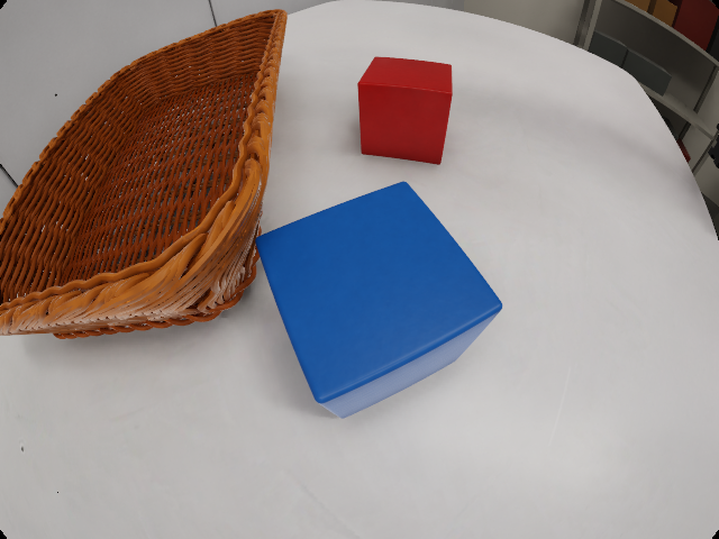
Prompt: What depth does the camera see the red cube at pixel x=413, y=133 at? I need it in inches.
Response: approx. 6.0 in

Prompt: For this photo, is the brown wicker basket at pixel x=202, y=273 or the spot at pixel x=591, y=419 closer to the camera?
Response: the brown wicker basket at pixel x=202, y=273

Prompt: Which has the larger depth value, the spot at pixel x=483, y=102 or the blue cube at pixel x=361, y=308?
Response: the spot at pixel x=483, y=102

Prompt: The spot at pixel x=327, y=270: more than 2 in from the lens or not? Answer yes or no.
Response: yes

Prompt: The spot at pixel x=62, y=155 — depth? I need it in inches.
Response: approx. 5.3 in

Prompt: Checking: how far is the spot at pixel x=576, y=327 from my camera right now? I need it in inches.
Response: approx. 4.4 in

